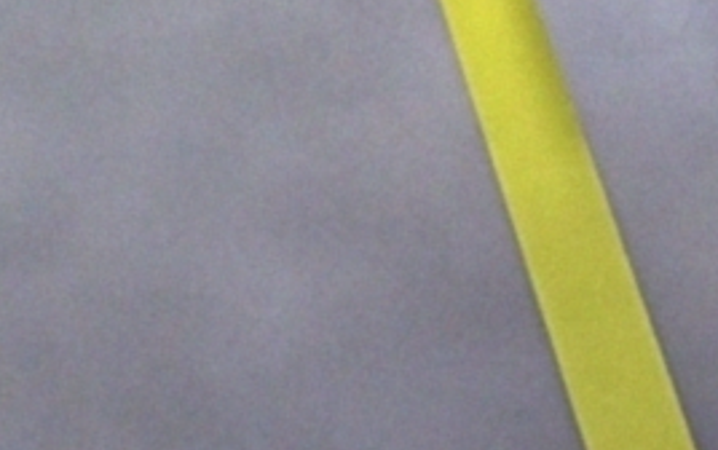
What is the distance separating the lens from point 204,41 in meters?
1.51

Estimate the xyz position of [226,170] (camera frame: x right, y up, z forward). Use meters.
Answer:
(-0.063, 0.026, 1.450)

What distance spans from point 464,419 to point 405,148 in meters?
0.16

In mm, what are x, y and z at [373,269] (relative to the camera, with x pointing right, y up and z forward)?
(7, -20, 1409)

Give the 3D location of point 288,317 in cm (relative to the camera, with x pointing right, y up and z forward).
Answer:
(-3.2, -4.2, 139.0)

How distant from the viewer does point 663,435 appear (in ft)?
4.41

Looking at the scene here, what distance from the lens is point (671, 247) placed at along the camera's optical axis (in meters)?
1.42

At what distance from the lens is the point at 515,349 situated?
1.38 m

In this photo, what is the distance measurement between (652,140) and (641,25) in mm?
78

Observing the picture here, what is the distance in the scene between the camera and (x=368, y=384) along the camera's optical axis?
4.477 ft

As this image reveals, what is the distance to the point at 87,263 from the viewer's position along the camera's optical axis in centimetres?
141.1

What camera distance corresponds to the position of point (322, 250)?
141.6cm

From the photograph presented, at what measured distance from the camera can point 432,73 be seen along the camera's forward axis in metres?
1.49

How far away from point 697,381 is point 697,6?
0.24 metres

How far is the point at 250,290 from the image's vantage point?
1.40m

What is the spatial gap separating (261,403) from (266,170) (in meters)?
0.14

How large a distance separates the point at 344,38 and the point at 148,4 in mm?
101

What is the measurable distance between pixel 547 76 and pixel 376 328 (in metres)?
0.18
